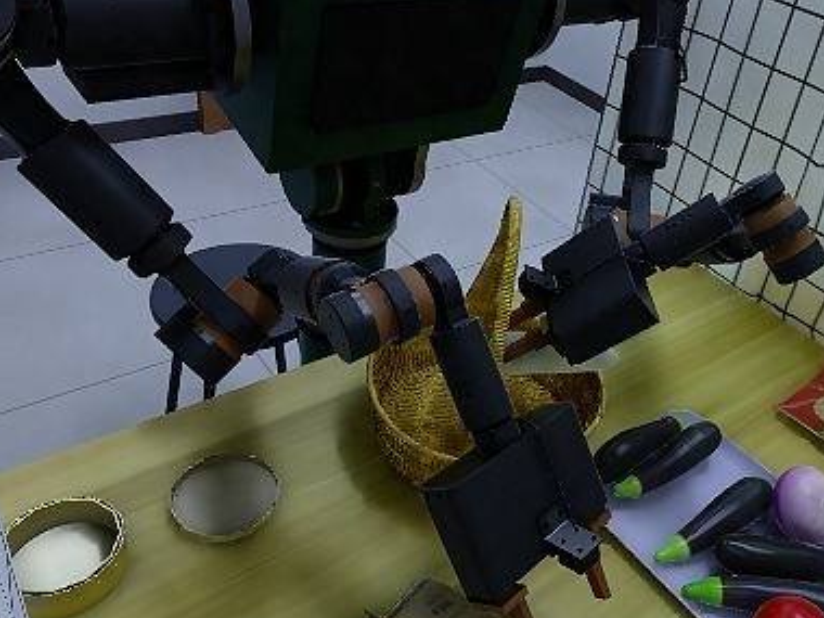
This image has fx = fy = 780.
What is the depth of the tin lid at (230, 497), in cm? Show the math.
Physical size ≈ 9.9 cm
Edge pixels: (169, 497), (277, 497)
Size in the image = 277 - 169 = 108 px
Distance from the camera = focal length · physical size / size in the image = 780 · 9.9 / 108 = 71.5 cm
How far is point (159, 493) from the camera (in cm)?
74.3
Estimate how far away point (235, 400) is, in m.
0.857
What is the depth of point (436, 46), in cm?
82.4
